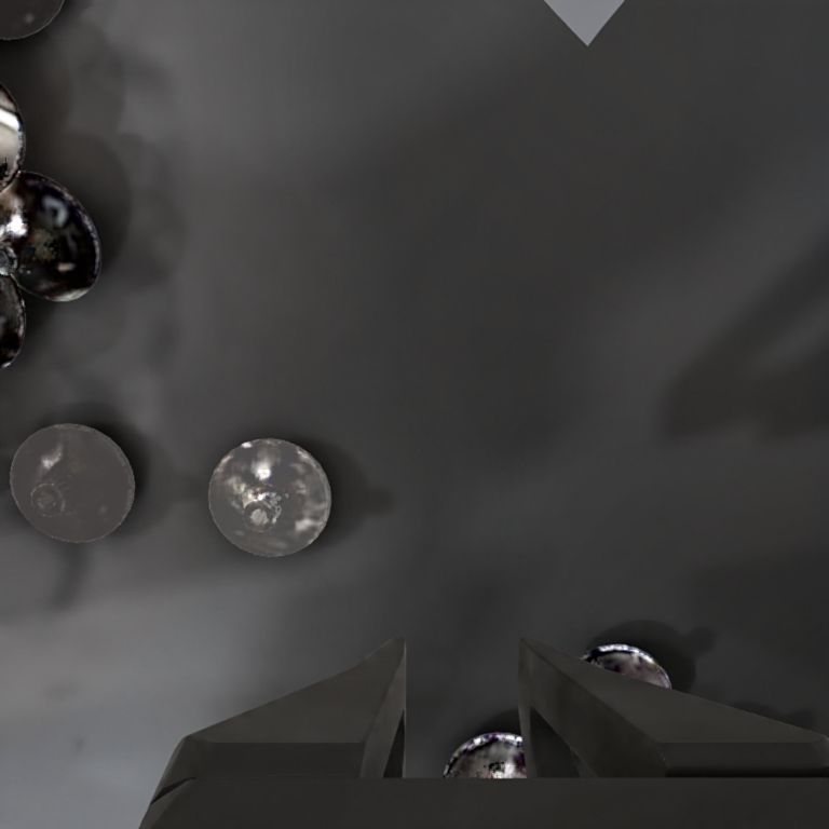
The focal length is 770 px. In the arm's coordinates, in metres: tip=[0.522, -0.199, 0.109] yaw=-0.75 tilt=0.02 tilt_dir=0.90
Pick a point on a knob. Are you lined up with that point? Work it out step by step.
Knob: at (287, 507)
Spot straight below the gripper: (450, 564)
Offset right in the picture ≈ -0.040 m
Offset up in the picture ≈ 0.019 m
Picture right, in the arm's axes = (cos(yaw), sin(yaw)) = (cos(-0.75), sin(-0.75)) = (0.732, -0.682)
Picture up, in the arm's axes = (-sin(yaw), cos(yaw)) = (0.682, 0.732)
Move = offset right × picture right + offset up × picture up = -0.040 × (0.732, -0.682) + 0.019 × (0.682, 0.732) = (-0.016, 0.041) m
Goal = tip + move = (0.522, -0.199) + (-0.016, 0.041) = (0.506, -0.158) m
Length of the move = √((-0.016)² + 0.041²) = 0.044 m
Lined up (within 0.02 m)? 0.044 ≥ 0.02, so no
